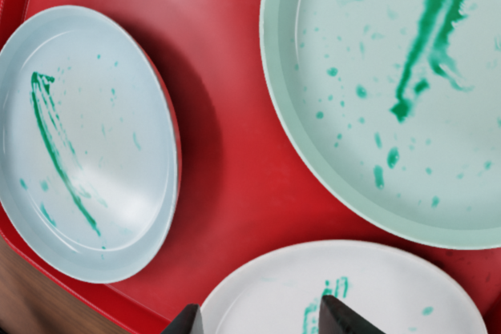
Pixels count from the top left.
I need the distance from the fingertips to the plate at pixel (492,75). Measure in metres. 0.140
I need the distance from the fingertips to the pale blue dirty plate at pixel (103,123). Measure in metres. 0.164
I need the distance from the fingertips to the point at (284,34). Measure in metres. 0.119
